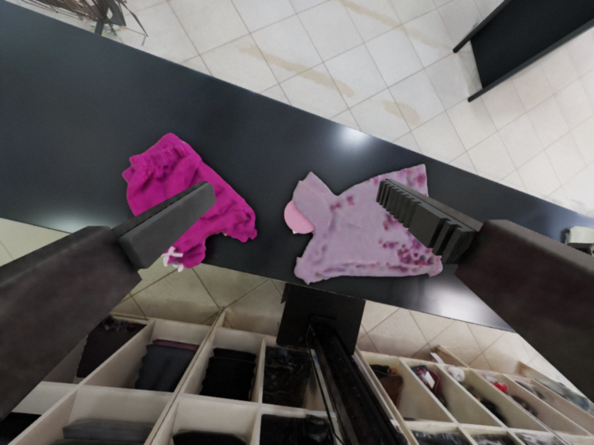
Has the point at (225, 170) got more than 70 cm of space between it and the camera? Return a boolean. Answer: False
Is the point at (224, 285) further back in the scene than the point at (325, 214)? Return a boolean. Answer: True
Camera-to-point at (183, 38) range? Round it. Answer: Roughly 127 cm.
Out of the point at (264, 399) and the point at (329, 269), which one is the farther away? Answer: The point at (264, 399).
Say the depth of the point at (314, 126). Round it. Answer: Roughly 34 cm.
